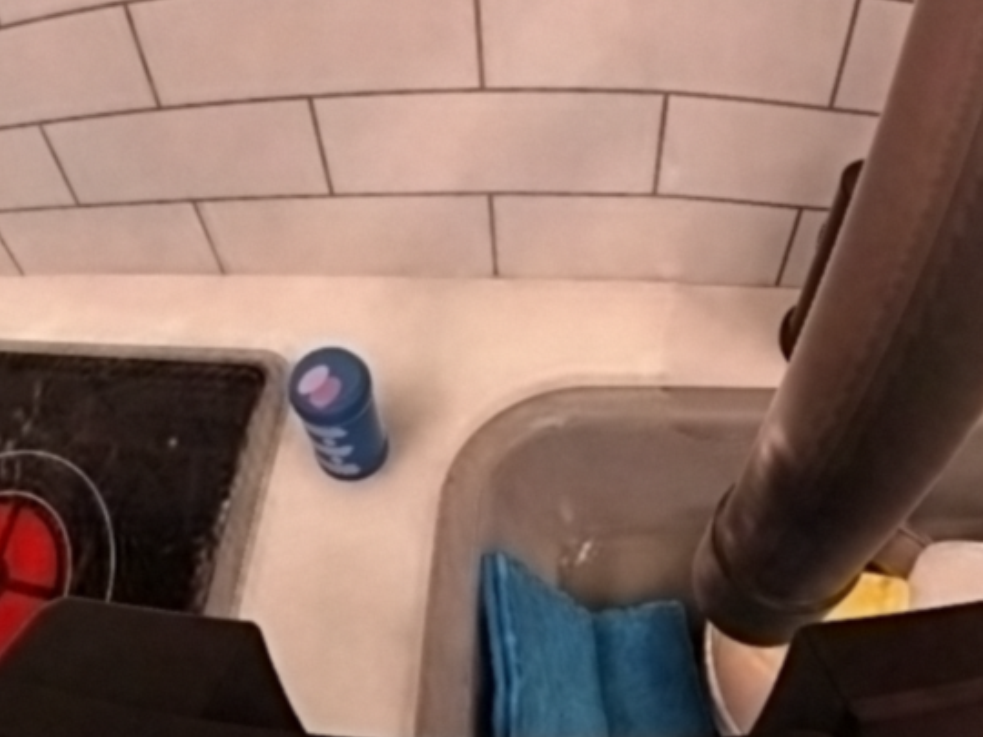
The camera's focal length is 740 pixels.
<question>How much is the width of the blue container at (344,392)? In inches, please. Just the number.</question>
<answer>0.8</answer>
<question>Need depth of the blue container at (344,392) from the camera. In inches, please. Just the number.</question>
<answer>6.9</answer>
